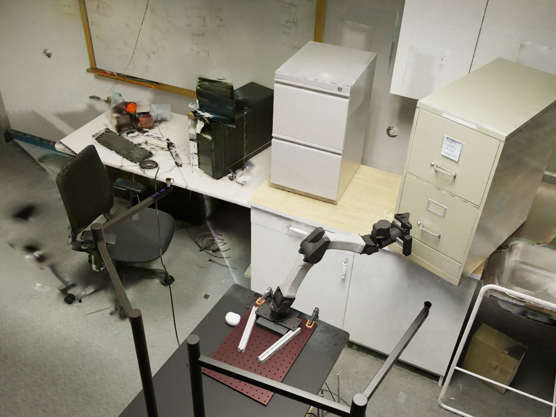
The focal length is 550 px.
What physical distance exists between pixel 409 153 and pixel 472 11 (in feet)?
2.679

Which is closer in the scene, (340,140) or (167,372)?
(167,372)

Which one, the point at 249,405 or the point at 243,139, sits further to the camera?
the point at 243,139

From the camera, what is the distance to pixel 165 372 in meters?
2.183

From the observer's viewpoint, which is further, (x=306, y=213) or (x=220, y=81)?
(x=220, y=81)

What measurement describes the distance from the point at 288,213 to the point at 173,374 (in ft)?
3.400

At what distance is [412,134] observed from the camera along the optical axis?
229.0 cm

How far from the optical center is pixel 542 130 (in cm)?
232.5

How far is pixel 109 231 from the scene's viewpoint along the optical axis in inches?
131.86

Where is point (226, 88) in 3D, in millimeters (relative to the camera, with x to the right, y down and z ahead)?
(-297, -692, 3157)

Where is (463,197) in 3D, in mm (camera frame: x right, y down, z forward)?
(759, -45, 2238)

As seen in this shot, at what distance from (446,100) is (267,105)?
4.927ft

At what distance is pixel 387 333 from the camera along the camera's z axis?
3.029 metres

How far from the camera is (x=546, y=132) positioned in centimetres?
238.8

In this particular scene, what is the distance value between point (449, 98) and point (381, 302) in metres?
1.185

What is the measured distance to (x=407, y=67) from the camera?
2862 mm

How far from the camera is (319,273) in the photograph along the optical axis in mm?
3017
